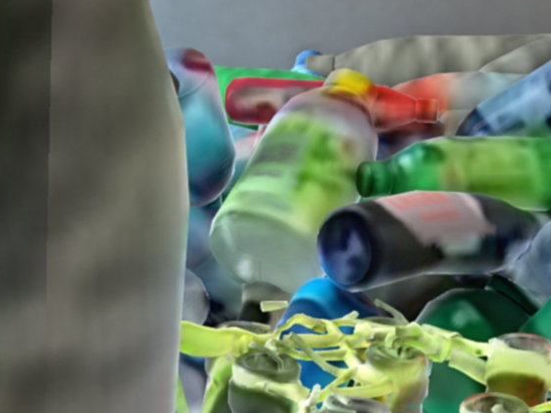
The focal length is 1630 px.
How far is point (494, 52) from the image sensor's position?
4.671 feet

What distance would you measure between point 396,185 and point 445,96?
0.535 ft

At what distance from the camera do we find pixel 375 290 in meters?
1.233

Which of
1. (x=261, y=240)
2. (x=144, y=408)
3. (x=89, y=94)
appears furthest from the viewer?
(x=261, y=240)

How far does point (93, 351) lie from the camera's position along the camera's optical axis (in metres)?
0.328

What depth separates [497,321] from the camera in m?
1.124

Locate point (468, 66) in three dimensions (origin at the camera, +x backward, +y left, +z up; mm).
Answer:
(-1423, -168, 122)

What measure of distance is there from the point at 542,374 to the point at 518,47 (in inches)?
29.95

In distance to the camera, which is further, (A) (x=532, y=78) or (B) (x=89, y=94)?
(A) (x=532, y=78)

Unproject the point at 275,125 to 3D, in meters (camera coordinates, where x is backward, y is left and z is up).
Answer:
(-1.264, 0.000, 0.063)

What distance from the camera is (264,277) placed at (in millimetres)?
1228

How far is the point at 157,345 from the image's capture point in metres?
0.341

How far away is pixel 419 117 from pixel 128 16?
1.010 metres

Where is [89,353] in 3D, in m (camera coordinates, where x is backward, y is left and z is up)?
(-0.328, 0.037, -0.029)

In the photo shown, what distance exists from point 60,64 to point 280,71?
111.9cm

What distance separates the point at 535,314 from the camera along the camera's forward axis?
112.1 cm

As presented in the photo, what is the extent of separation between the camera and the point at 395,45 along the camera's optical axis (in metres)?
1.441

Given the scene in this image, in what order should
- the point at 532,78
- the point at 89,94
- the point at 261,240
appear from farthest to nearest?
the point at 532,78 > the point at 261,240 > the point at 89,94

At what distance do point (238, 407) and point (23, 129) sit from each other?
1.170ft

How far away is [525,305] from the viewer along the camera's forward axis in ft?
3.777

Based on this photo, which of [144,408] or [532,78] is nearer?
[144,408]

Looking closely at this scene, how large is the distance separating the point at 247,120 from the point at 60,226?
103.0cm

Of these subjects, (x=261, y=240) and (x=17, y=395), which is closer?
(x=17, y=395)
